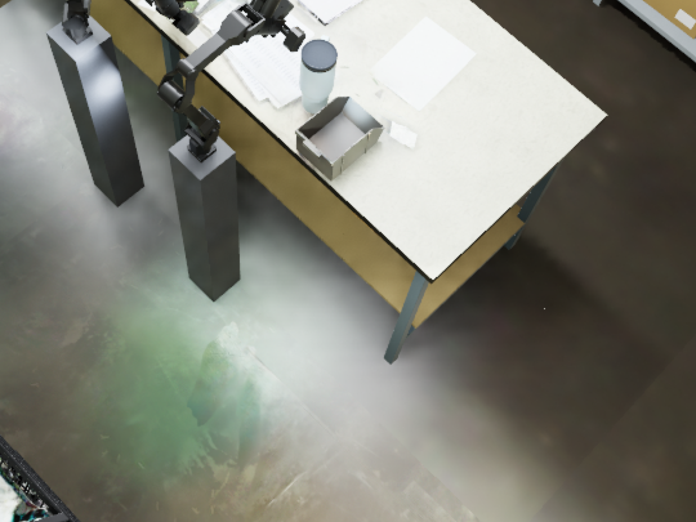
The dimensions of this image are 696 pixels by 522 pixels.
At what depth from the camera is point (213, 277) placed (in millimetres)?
3606

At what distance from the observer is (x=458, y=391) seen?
3.747 meters

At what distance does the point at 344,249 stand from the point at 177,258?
68.8 centimetres

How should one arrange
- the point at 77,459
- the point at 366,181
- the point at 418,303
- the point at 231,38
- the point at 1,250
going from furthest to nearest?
the point at 1,250, the point at 77,459, the point at 418,303, the point at 366,181, the point at 231,38

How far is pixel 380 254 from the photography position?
3.671 meters

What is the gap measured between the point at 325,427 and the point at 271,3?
5.478 ft

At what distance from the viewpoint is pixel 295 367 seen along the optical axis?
12.251ft

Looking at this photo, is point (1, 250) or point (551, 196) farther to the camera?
point (551, 196)

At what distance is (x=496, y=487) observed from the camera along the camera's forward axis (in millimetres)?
3608

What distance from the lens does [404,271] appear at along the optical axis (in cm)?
365.1

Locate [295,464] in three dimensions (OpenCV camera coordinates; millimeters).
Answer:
(-189, 738, 3585)

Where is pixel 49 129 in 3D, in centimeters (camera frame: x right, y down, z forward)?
(-121.6, -53.6, 406.5)

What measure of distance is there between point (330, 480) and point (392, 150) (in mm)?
1277

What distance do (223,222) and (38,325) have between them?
0.939 m

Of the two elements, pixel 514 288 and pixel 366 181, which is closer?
pixel 366 181

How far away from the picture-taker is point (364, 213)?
2.912m

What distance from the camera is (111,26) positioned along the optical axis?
156.39 inches

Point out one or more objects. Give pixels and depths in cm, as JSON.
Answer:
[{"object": "light blue tumbler", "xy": [316, 85], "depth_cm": 286.8}, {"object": "grey open box", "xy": [343, 116], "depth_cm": 303.5}]
